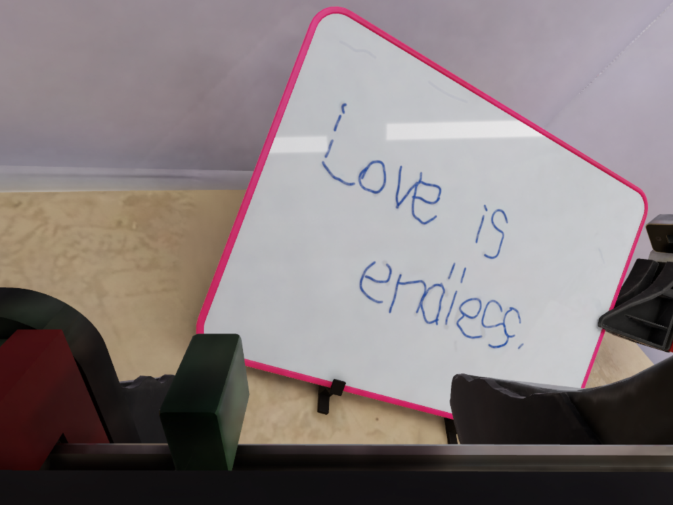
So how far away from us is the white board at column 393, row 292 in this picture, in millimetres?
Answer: 384 mm.
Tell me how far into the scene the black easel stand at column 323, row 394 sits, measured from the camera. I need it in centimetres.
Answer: 38.7 cm.
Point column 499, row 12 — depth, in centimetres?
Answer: 55.7 cm.
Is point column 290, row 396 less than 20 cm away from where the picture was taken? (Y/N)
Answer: N.
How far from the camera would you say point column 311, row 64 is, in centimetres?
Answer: 33.9 cm.
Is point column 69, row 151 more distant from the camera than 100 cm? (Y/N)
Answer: N.
